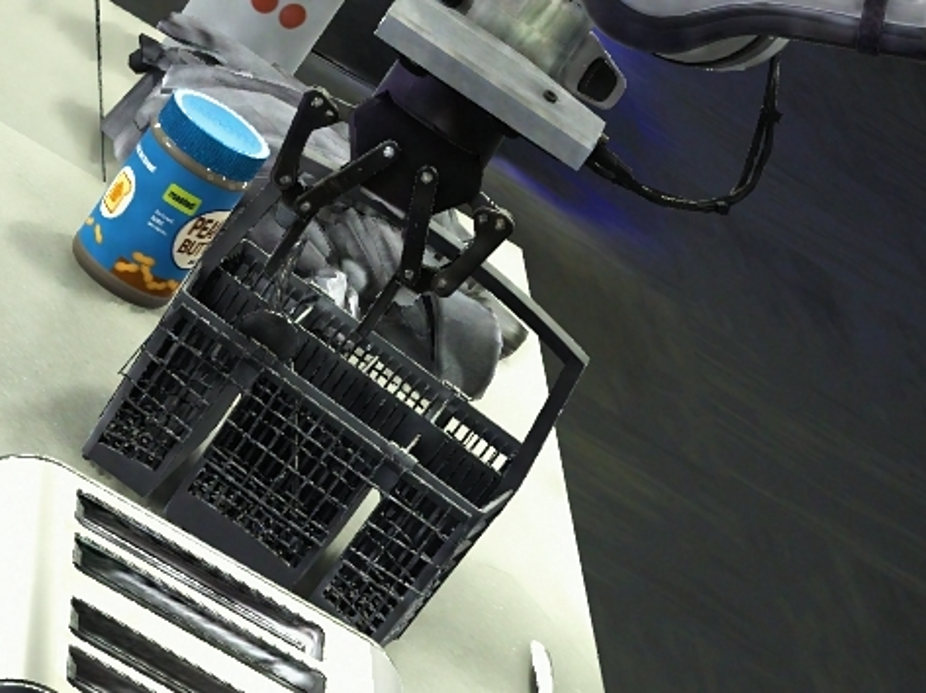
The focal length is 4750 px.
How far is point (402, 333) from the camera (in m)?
3.191
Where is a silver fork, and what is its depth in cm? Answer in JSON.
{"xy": [547, 672], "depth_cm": 288.9}
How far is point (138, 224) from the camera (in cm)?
297.9
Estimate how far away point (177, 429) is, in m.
2.740
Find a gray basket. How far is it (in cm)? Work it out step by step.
Location: (435, 468)
Endpoints: (182, 286), (500, 511)
Apparent size = √((500 - 182)² + (511 - 286)²) = 390 px
Real size ≈ 23.3 cm
Depth = focal length · real size / apparent size = 4750 · 23.3 / 390 = 283.8 cm
